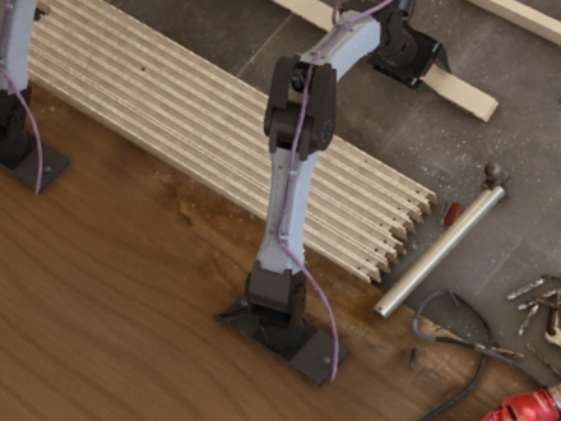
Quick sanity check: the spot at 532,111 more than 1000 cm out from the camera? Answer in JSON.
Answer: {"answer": false}
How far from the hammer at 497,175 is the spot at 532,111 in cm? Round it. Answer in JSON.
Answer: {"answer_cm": 19}
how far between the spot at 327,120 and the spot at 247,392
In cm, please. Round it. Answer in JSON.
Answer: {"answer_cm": 46}
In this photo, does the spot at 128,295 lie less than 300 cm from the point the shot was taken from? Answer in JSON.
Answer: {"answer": false}
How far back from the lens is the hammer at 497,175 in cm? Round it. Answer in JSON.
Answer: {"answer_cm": 451}
